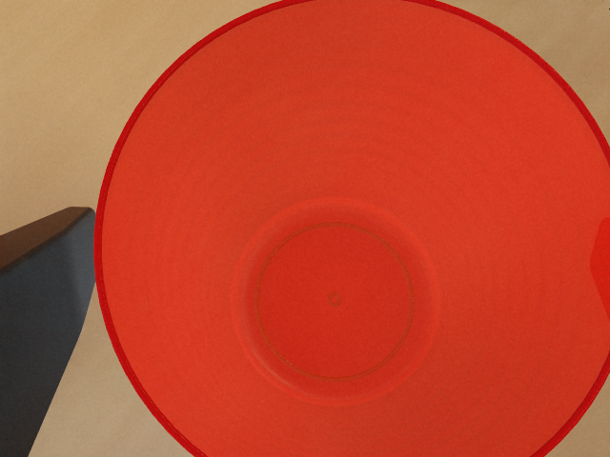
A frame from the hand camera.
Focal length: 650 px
distance camera the surface at (105, 445)
[centimetres]
Answer:
16.4 cm.
What's the distance from my viewpoint to the surface at (48, 392) in centimetres?
Answer:
9.4 cm.
Quick one: depth of the surface at (72, 20) in centimetres?
Answer:
19.1 cm.
hey which is further back, the surface at (71, 68) or the surface at (76, 248)
Answer:
The surface at (71, 68).
From this vantage point, how far off is the surface at (580, 427) in centimetres?
Answer:
16.6 cm.
What's the depth of the surface at (53, 329) in this frame in centimetres?
Answer:
9.4 cm.
